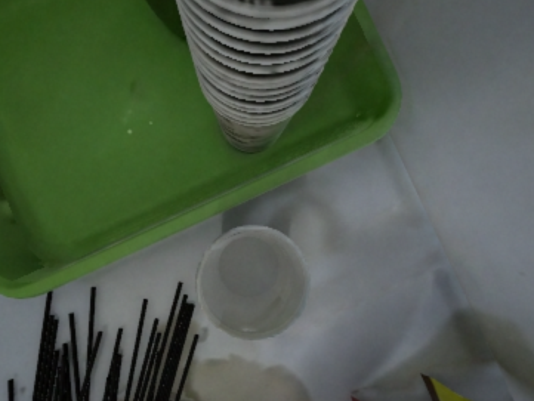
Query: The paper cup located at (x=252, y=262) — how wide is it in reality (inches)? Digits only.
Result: 2.7
